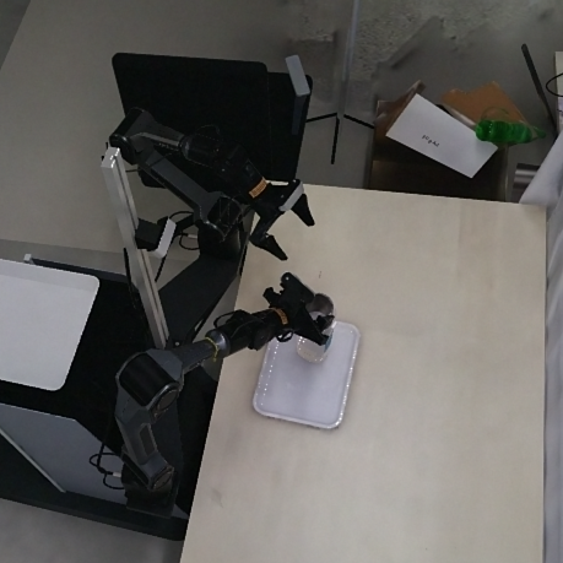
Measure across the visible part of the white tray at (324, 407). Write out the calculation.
Physical size ≈ 19.4 cm
Edges: (263, 360), (350, 378)
Size in the image = √((350 - 263)² + (378 - 360)²) = 89 px
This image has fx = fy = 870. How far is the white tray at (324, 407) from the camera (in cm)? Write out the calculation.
Distance from the camera = focal length × physical size / size in the image = 870 × 19.4 / 89 = 189.6 cm
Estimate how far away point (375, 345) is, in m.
1.956
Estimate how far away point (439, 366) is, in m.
1.912
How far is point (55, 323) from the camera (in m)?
2.056
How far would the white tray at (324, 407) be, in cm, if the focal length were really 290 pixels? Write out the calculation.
Distance from the camera = focal length × physical size / size in the image = 290 × 19.4 / 89 = 63.2 cm
